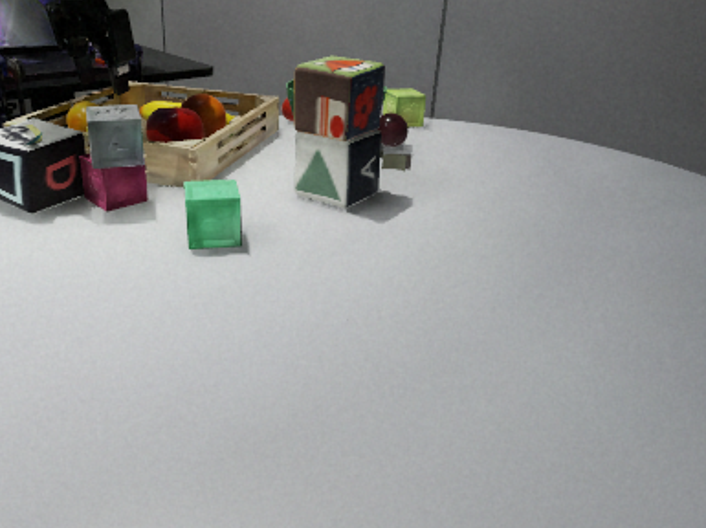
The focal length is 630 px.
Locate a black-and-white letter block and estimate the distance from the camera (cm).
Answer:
(37, 184), 65.3 cm

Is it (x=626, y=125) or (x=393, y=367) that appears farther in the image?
(x=626, y=125)

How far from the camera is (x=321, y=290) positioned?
566mm

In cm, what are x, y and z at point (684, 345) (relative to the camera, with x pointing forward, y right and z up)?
(53.0, 26.2, -6.5)

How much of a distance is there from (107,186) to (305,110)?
0.238 metres

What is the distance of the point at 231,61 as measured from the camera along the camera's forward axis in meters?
2.278

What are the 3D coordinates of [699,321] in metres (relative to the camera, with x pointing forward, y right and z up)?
(0.565, 0.292, -0.048)

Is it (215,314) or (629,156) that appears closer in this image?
(215,314)

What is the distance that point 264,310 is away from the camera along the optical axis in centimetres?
52.9

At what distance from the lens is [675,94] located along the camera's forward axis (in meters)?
1.521

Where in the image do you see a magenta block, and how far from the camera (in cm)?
[127, 186], 69.5 cm

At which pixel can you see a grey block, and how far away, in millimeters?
(121, 123), 644 millimeters

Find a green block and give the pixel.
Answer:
(206, 215)

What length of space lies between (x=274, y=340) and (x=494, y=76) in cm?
144.7

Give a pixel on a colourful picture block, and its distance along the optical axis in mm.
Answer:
[353, 88], 673 mm

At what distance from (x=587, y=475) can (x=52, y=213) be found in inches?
22.93

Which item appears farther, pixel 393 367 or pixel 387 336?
pixel 387 336

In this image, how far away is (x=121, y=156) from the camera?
663mm

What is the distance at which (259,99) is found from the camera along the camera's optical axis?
0.989 meters

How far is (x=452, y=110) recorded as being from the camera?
185.2 centimetres

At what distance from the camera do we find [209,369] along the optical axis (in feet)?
1.487

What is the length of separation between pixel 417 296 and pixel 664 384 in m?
0.200
